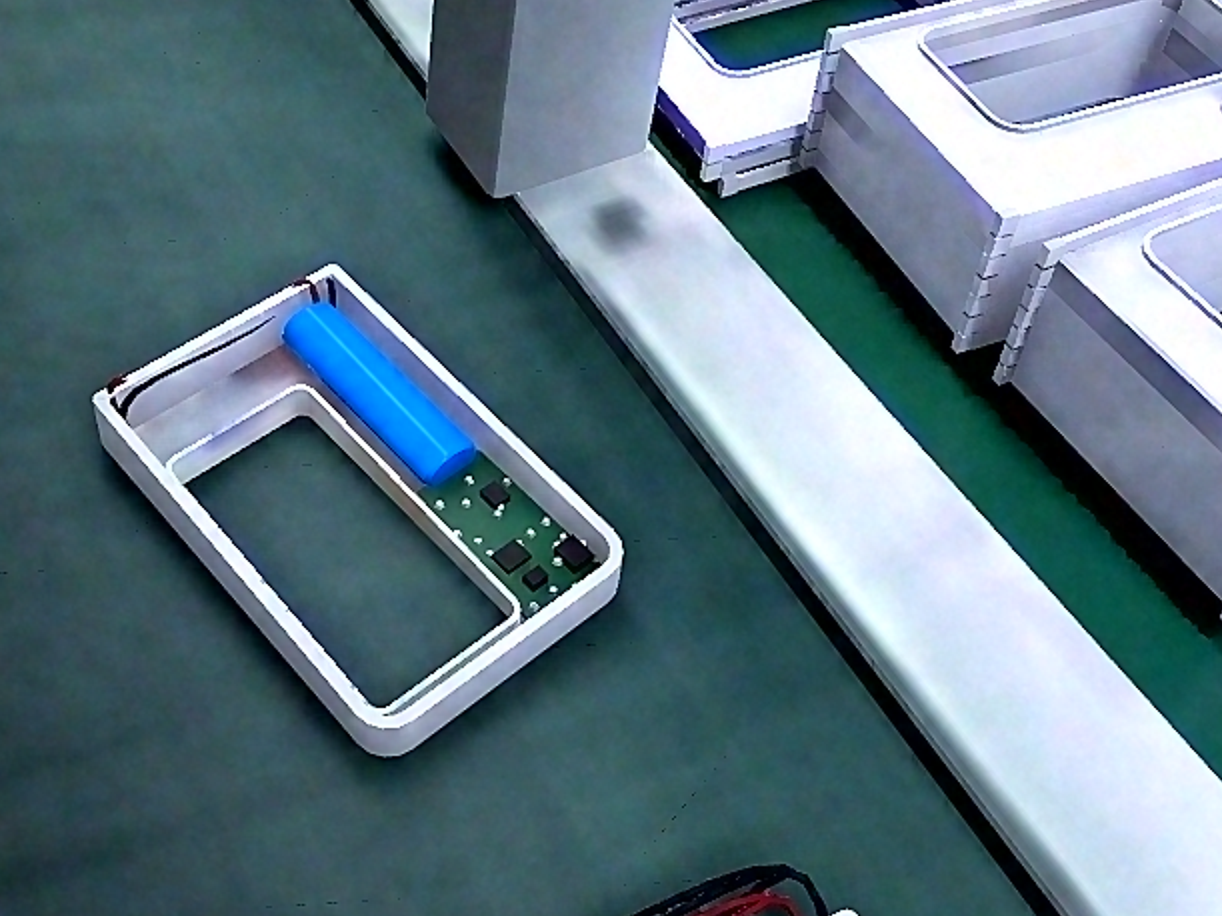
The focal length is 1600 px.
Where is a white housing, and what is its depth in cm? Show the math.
Location: (169, 405)
Edge pixels: (234, 598), (471, 395)
Size in pixels = sqrt((471 - 234)**2 + (598 - 395)**2) = 312 px
Real size ~ 6.4 cm
Distance = focal length * real size / size in pixels = 1600 * 6.4 / 312 = 32.8 cm
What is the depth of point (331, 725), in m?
0.292
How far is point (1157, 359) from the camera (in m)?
0.296
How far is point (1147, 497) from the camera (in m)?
0.310
